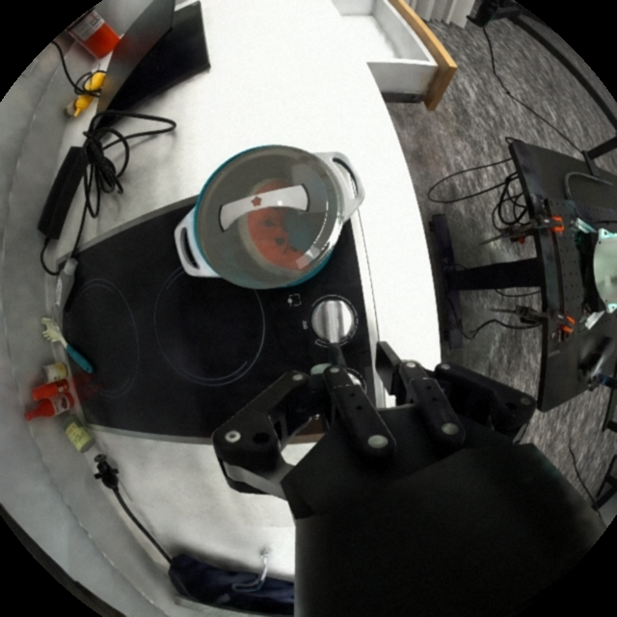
<question>Distance from the black power adapter at [61, 187] to the dark blue cloth at [242, 589], in cm? Leave out the unit.</question>
<answer>75.9</answer>
<question>How much distance lies between point [426, 137] and point [245, 327], point to point, in cm? Leave out the unit.</question>
<answer>139.9</answer>
<question>How much farther from the camera is the red bottle at [60, 386] than the stove knob at [333, 312], in cm? Leave out the unit.</question>
<answer>4.7</answer>
<question>Is point [343, 310] more distant from the camera than 13cm? Reply YES or NO.</question>
<answer>YES.</answer>
